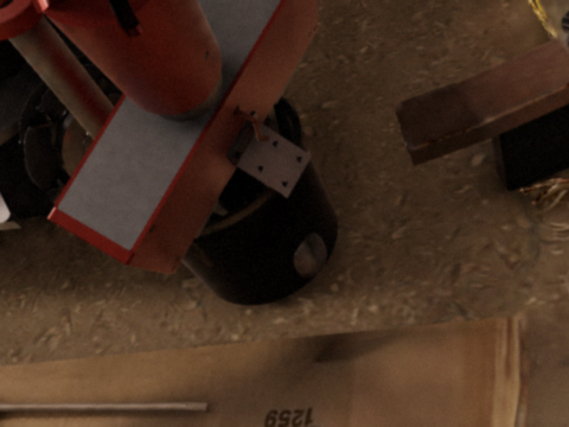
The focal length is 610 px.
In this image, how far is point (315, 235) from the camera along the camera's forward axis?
1.429ft

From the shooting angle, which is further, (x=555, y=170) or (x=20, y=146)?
(x=20, y=146)

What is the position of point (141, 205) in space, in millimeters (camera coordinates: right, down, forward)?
(-62, -3, 268)

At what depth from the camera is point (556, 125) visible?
40.4 cm

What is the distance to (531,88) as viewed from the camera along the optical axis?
0.382m

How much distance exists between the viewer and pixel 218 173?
31.8 centimetres

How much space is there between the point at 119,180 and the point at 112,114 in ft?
0.101

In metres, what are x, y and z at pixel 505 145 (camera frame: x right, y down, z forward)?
(0.149, -0.046, 0.408)

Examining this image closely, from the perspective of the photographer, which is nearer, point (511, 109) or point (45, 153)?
point (511, 109)

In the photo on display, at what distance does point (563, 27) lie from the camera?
48.1cm

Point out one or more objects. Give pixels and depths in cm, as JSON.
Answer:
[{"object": "brown rectangular block", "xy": [512, 110], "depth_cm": 37.9}]

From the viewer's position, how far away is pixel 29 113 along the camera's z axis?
18.55 inches

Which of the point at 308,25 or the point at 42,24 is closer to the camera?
the point at 42,24

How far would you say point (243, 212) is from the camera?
0.374 metres

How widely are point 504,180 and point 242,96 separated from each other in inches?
9.43

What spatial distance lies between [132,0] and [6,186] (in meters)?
0.532

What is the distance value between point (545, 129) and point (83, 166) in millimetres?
296

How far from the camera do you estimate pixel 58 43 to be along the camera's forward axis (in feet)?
1.004
